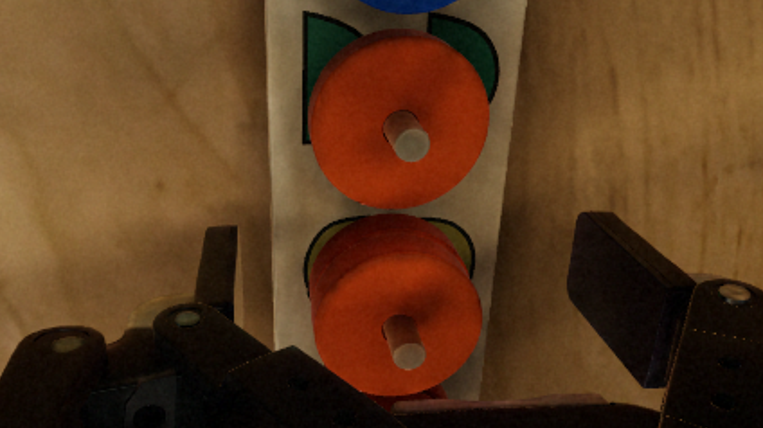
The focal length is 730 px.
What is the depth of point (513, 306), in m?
0.194
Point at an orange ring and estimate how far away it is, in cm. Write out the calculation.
Position in the image: (357, 151)
Opposite edges: (332, 183), (461, 54)
Span in pixels = √((461 − 332)² + (183 − 54)²) = 182 px
Real span ≈ 3.6 cm
Distance from the camera = focal length × real span / span in pixels = 730 × 3.6 / 182 = 14.4 cm
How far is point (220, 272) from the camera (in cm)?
13.8
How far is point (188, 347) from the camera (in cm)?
10.9
